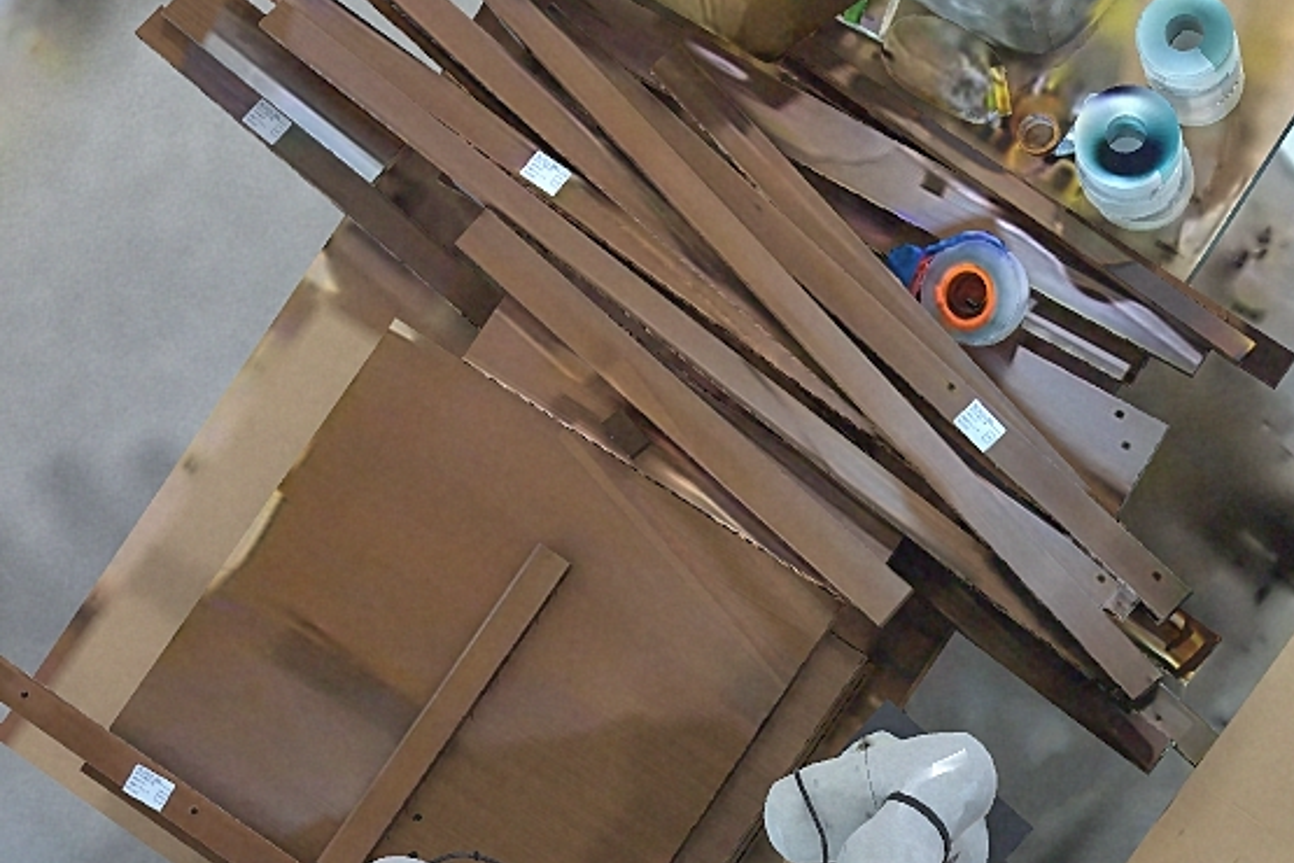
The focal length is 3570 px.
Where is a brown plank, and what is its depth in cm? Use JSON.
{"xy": [856, 476], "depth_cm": 454.7}
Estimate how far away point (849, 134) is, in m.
4.792
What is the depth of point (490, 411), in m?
4.681
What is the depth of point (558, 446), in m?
4.652
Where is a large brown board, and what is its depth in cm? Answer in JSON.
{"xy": [371, 500], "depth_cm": 467.5}
